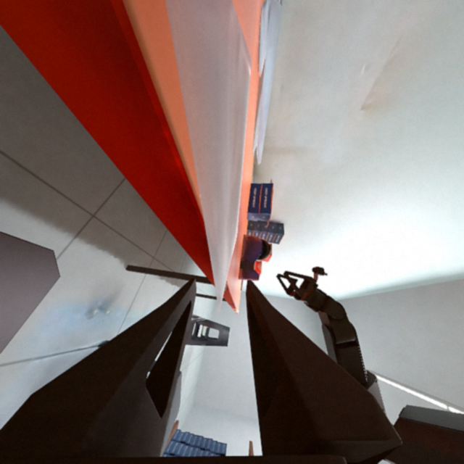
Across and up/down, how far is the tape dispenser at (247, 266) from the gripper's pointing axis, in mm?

It's 66 millimeters right and 226 millimeters down in the gripper's frame.

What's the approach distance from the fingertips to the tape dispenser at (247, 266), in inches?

12.0 inches.

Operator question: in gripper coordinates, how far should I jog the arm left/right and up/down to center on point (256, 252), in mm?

To center point (256, 252) on the tool axis, the gripper moves 99 millimeters right and 192 millimeters down.

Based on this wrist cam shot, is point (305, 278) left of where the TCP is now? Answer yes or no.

no

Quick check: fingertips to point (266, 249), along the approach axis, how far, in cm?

36.4 centimeters forward.

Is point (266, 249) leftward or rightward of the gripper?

Right, no doubt.

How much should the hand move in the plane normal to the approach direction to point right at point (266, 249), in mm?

The sideways and vertical offset from the gripper's axis to point (266, 249) is 142 millimeters right and 196 millimeters down.

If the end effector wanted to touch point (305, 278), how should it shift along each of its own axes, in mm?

The hand-frame displacement from the fingertips to point (305, 278) is 237 millimeters right, 224 millimeters down and 244 millimeters forward.

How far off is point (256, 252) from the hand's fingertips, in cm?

My estimate: 40.1 centimeters.

